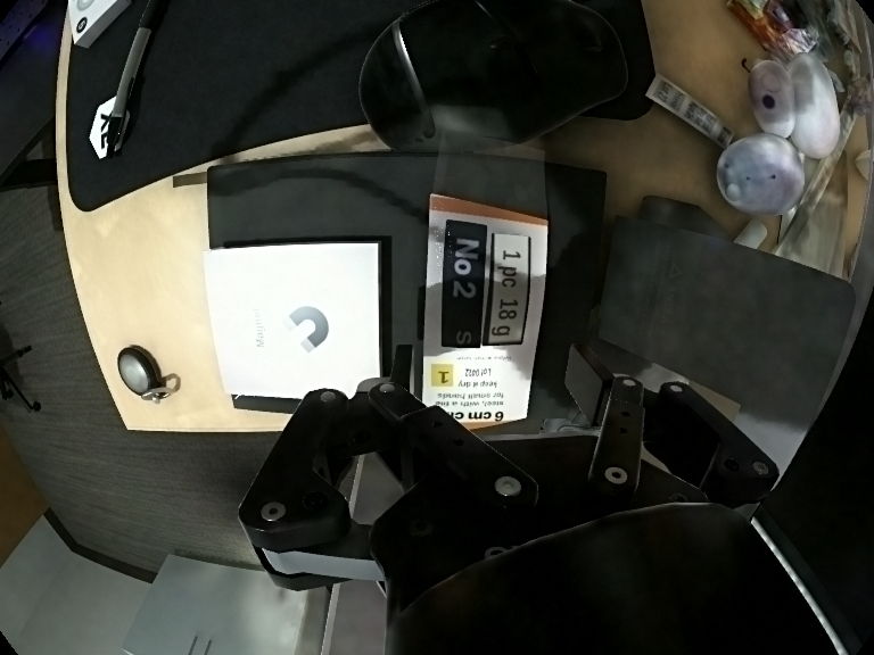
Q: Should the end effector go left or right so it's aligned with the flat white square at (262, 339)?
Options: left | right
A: left
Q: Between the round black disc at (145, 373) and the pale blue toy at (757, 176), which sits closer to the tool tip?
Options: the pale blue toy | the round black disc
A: the pale blue toy
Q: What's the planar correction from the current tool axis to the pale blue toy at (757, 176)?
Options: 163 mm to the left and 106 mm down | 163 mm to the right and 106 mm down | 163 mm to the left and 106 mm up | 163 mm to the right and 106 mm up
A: 163 mm to the right and 106 mm up
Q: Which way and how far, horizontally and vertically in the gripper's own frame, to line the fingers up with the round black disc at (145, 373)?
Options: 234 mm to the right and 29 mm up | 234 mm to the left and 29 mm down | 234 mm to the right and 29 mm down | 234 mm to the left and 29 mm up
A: 234 mm to the left and 29 mm down
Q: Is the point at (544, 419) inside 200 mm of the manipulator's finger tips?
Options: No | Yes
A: Yes
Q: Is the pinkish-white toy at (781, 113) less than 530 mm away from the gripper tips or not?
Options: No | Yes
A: Yes
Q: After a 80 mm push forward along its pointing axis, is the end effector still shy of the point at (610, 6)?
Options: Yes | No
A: No
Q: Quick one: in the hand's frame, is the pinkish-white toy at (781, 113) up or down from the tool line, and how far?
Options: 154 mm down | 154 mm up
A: 154 mm up
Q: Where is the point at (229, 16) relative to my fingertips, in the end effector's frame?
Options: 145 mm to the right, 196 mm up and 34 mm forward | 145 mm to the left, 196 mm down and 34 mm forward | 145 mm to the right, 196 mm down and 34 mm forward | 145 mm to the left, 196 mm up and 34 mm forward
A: 145 mm to the left, 196 mm up and 34 mm forward
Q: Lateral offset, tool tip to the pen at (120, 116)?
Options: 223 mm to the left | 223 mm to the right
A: 223 mm to the left
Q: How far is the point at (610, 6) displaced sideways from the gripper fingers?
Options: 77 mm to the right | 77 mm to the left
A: 77 mm to the right
